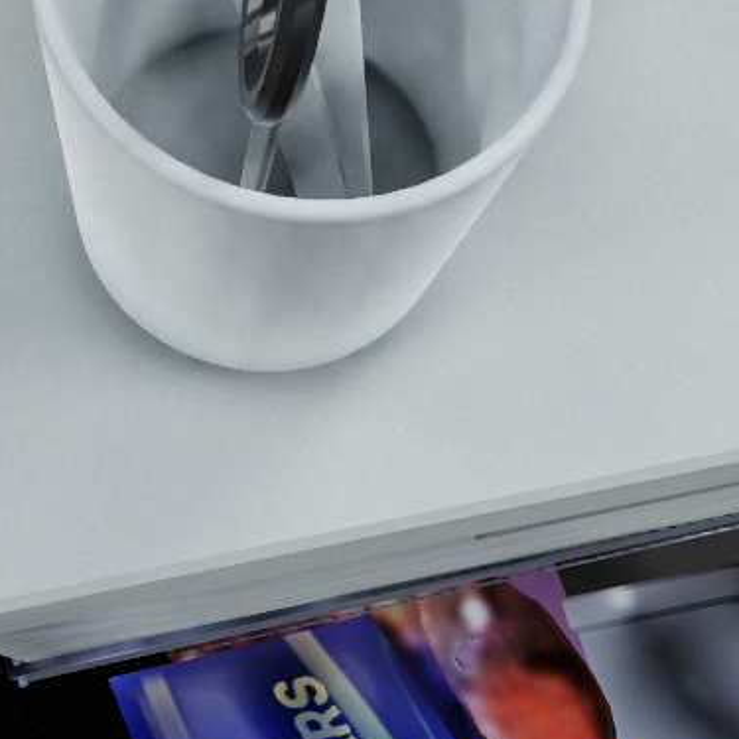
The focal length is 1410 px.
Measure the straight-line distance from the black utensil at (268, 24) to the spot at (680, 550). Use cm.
About 118.4 centimetres.

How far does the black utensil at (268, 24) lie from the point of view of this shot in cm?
About 16.3 centimetres.

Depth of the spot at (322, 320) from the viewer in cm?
About 21.5 centimetres.

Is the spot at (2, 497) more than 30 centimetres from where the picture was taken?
No.

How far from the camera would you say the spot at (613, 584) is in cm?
About 128.1 centimetres.

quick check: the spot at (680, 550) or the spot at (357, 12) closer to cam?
The spot at (357, 12).

